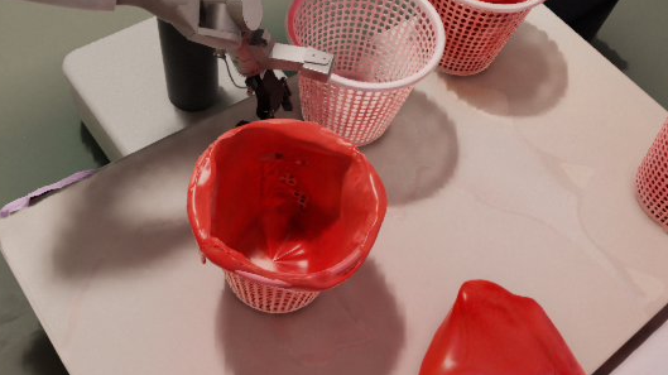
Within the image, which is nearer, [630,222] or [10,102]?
[630,222]

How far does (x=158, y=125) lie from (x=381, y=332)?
777mm

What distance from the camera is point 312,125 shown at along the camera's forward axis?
107.2 cm

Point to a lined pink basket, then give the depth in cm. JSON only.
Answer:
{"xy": [243, 207], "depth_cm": 118.1}

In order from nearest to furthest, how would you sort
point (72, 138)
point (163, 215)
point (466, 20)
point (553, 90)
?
point (163, 215) < point (466, 20) < point (553, 90) < point (72, 138)

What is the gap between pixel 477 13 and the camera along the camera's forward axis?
1.327 meters

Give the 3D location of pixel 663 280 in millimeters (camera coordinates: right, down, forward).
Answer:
(664, 188, 1317)

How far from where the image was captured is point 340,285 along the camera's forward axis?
1.219 metres

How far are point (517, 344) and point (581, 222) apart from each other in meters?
0.369

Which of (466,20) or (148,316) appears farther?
(466,20)

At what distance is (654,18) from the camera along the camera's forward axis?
7.784ft

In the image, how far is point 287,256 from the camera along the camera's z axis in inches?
47.56

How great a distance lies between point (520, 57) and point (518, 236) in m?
0.498

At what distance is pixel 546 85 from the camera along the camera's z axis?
154.8cm

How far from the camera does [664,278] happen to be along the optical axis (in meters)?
1.320

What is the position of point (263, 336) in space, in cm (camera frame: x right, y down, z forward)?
(-12.6, 26.5, 115.1)

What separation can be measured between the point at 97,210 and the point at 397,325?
61.0 centimetres

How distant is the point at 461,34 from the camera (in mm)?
1386
